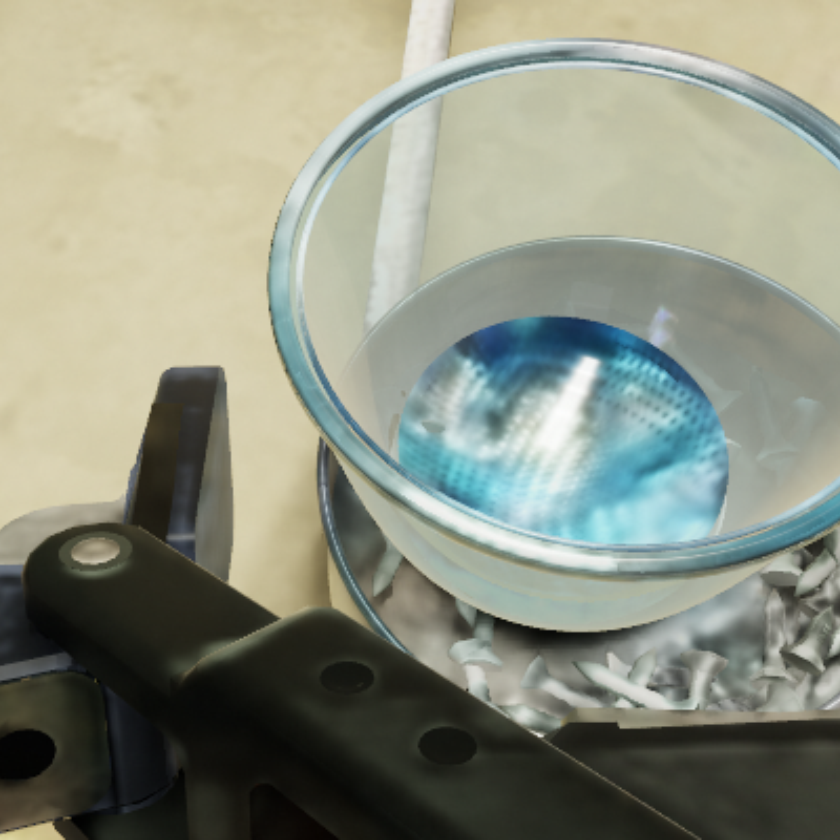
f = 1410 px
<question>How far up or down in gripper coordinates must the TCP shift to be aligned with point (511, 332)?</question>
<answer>Down by 12 millimeters.</answer>
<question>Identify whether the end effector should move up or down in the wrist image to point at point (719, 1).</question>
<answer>Up.</answer>
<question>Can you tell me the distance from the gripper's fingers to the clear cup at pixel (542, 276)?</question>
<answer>48 millimeters.</answer>
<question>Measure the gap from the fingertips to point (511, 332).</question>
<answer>48 millimeters.</answer>
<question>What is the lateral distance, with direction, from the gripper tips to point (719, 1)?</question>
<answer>Right by 51 millimeters.</answer>
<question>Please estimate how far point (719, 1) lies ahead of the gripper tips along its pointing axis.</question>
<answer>153 millimeters.</answer>
